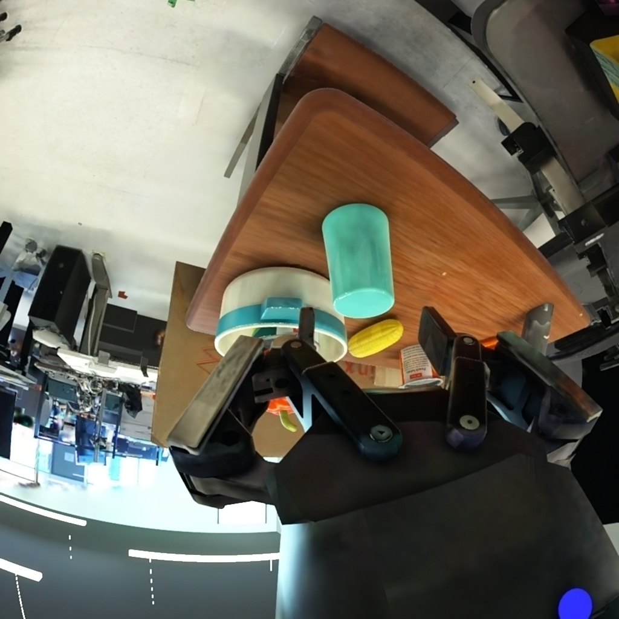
The extra depth of point column 185, row 17 over the yellow corn cob near column 371, row 336 is 0.140 m.
By my estimate, the teal cup near column 362, row 269 is 0.179 m from the camera.
Of point column 158, row 405 and point column 333, row 505, the one farther from the camera is point column 158, row 405.
